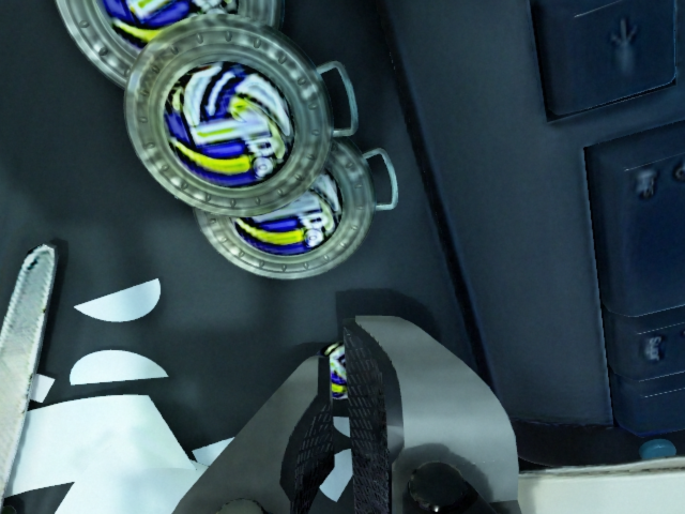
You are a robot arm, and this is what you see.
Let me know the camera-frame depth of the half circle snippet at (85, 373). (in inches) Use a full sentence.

Seen from the camera, the half circle snippet at (85, 373) lies at a depth of 5.0 inches.

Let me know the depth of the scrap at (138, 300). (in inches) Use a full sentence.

Seen from the camera, the scrap at (138, 300) lies at a depth of 4.6 inches.

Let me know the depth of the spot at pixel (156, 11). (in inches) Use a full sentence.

Seen from the camera, the spot at pixel (156, 11) lies at a depth of 3.4 inches.

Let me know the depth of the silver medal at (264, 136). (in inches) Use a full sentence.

Seen from the camera, the silver medal at (264, 136) lies at a depth of 3.8 inches.

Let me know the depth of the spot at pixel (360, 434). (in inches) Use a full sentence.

Seen from the camera, the spot at pixel (360, 434) lies at a depth of 4.2 inches.

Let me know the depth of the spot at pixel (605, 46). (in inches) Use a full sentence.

Seen from the camera, the spot at pixel (605, 46) lies at a depth of 3.0 inches.

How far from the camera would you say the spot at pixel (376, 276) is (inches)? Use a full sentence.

The spot at pixel (376, 276) lies at roughly 4.6 inches from the camera.

